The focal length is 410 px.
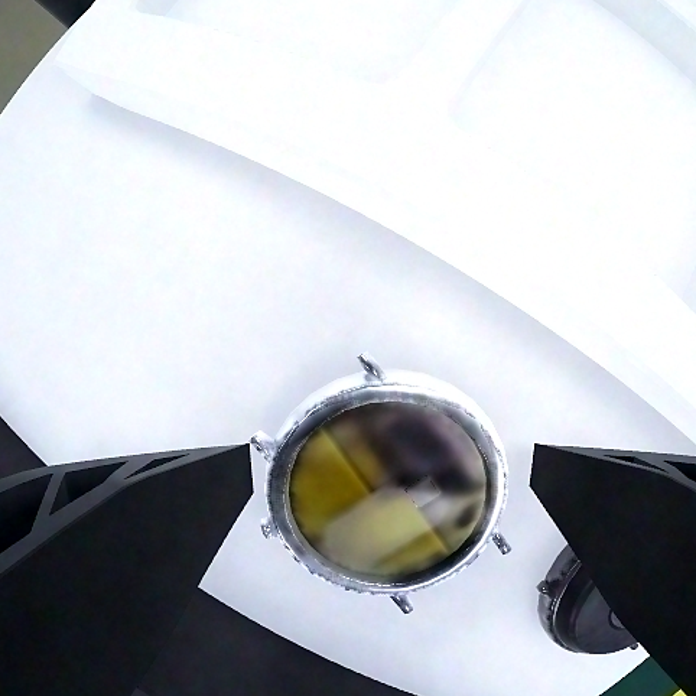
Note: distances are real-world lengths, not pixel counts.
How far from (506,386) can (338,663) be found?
97 mm

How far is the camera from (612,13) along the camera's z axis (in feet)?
0.211

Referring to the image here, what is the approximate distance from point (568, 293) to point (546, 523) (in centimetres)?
6.6

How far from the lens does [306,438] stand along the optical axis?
0.274 ft

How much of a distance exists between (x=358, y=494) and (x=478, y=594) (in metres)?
0.050

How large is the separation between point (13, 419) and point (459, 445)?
12.9 cm

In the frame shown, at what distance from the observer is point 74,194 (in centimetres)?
9.0

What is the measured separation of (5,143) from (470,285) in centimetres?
14.8

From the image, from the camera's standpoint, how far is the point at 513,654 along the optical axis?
0.098m

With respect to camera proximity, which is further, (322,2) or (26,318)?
(26,318)

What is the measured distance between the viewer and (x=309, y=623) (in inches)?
3.91

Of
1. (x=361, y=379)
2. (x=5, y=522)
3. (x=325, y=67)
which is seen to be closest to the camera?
(x=5, y=522)

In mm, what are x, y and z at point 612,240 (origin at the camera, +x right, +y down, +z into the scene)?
(45, -19, 59)

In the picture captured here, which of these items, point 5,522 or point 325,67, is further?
point 325,67

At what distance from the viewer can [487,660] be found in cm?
9.9

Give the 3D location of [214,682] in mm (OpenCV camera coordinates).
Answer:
(-32, 77, 71)

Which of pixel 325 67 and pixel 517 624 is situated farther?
pixel 517 624

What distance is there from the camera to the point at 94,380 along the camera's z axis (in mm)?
95

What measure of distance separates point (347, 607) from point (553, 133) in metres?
0.126

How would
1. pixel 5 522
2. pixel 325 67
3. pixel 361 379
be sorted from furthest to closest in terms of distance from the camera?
pixel 361 379 > pixel 325 67 > pixel 5 522

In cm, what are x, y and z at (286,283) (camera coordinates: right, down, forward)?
(-1.4, -1.4, 9.1)

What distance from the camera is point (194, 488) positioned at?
0.060m

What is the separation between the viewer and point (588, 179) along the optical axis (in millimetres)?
70
